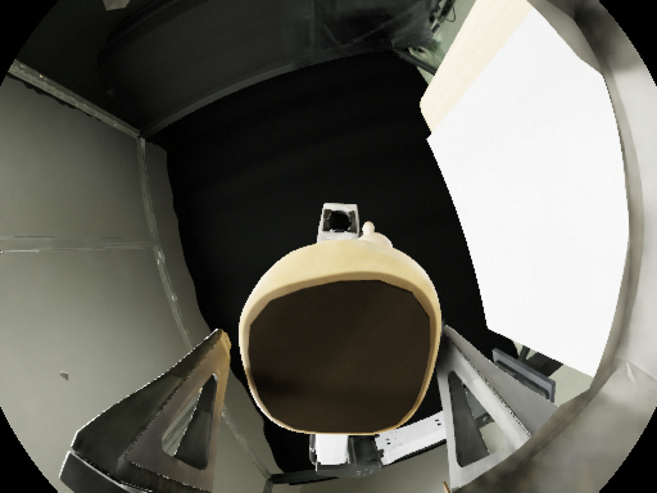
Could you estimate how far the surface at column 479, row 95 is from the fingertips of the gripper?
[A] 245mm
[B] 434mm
[B]
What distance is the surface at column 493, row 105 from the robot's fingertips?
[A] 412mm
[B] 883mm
[A]
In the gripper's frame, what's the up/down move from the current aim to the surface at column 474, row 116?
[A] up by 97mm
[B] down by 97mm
[A]
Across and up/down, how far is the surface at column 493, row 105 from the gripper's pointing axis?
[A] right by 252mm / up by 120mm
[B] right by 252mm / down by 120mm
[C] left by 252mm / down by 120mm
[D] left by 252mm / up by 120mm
[A]
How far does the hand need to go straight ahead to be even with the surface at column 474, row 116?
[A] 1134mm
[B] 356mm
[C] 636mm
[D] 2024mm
[B]
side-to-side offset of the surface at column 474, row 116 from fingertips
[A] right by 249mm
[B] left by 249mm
[A]
